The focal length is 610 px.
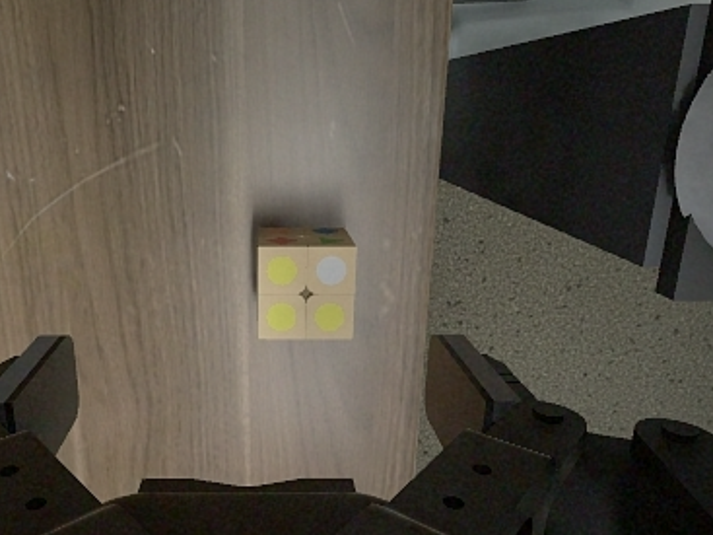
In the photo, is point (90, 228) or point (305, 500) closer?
point (305, 500)

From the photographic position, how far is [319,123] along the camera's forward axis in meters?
0.338

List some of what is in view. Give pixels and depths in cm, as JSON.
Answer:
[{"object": "wooden puzzle cube", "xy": [302, 285], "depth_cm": 30.8}]

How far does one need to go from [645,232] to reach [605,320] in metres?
1.043

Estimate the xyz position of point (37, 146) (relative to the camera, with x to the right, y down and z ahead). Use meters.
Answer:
(-0.174, -0.067, 0.317)

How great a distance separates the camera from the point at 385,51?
334 millimetres

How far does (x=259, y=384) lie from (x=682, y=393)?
1.317 meters

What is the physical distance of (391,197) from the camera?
0.354 metres

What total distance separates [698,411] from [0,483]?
1610 mm

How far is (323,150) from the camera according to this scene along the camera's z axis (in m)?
0.342

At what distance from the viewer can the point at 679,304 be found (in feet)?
4.521

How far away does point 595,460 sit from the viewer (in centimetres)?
10.6

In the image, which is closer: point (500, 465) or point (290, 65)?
point (500, 465)

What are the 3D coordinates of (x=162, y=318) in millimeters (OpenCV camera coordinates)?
(-116, 30, 352)

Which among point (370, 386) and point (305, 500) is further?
point (370, 386)

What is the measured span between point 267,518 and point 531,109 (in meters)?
0.513

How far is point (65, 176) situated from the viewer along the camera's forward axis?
323 millimetres

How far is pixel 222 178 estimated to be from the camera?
0.337 meters
